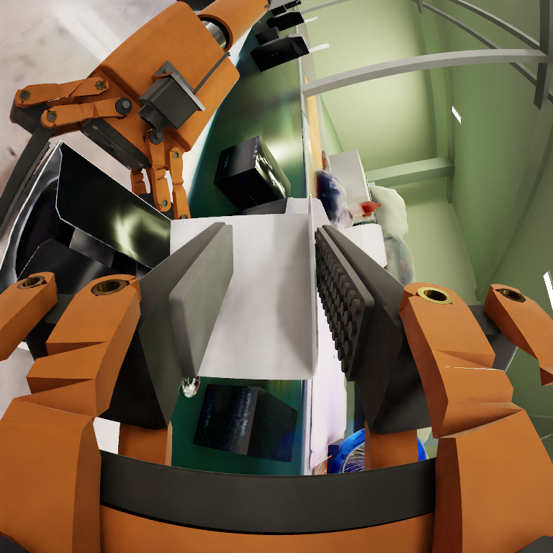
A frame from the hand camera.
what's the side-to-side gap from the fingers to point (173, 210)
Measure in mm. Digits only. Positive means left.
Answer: 65
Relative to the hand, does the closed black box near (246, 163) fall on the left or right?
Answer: left
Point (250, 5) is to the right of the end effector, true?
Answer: no
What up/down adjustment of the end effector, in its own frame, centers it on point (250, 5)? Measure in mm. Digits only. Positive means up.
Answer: 187
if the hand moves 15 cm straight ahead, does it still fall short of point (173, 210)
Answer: no
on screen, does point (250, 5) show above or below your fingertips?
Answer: above
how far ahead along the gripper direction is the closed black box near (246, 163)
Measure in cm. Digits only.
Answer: 28.4
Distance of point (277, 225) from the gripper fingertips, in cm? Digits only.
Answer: 1.9
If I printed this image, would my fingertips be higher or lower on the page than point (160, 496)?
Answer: higher
